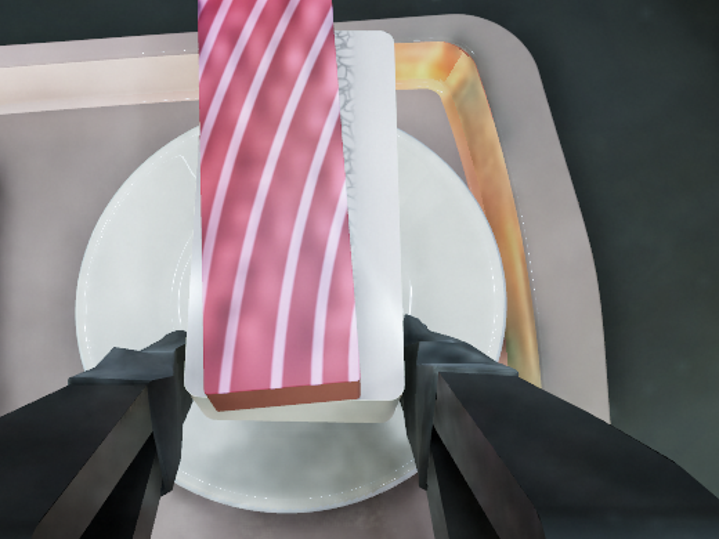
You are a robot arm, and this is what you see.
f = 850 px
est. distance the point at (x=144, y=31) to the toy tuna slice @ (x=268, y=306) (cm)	13.4
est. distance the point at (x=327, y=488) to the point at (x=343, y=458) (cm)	0.8
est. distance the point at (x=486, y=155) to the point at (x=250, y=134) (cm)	9.0
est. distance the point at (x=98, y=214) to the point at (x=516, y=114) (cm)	10.7
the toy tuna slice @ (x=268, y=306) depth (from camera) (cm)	13.0
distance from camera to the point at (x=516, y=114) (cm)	21.4
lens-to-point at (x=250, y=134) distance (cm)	14.0
